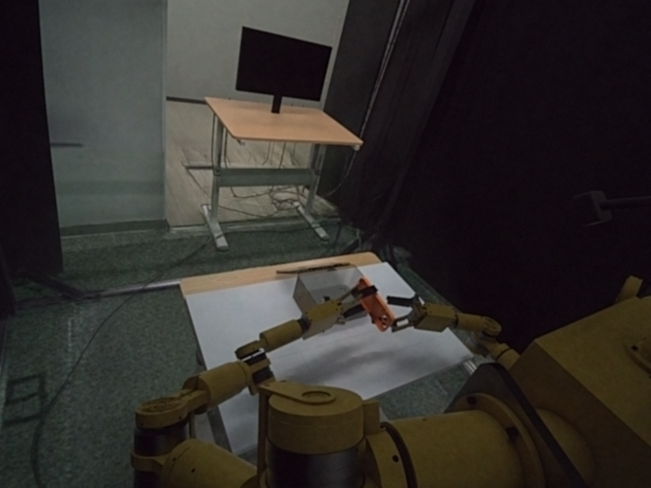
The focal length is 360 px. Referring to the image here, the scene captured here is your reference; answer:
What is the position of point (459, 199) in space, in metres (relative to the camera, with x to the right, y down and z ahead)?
(0.760, -0.250, 2.054)

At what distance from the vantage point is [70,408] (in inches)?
53.54

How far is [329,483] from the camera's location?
313 millimetres

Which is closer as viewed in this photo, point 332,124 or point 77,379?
point 77,379

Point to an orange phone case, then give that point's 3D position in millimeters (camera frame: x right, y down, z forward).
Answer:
(377, 307), at (145, 177, 1015)

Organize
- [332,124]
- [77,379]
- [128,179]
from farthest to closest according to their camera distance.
[332,124]
[128,179]
[77,379]

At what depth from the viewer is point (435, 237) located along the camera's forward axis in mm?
2237

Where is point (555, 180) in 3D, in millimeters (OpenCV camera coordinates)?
(1030, -286, 1628)

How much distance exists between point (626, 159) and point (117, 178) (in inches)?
94.65

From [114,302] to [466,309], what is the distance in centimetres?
190.7

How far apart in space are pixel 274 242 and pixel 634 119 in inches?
77.33

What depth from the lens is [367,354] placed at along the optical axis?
1.09 meters

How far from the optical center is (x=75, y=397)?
54.99 inches

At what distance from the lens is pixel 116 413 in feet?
4.54

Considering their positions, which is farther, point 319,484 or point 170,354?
point 170,354

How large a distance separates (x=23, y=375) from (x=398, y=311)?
57.91 inches

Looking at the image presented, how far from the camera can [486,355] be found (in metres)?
1.11

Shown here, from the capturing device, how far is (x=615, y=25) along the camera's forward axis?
1377 millimetres
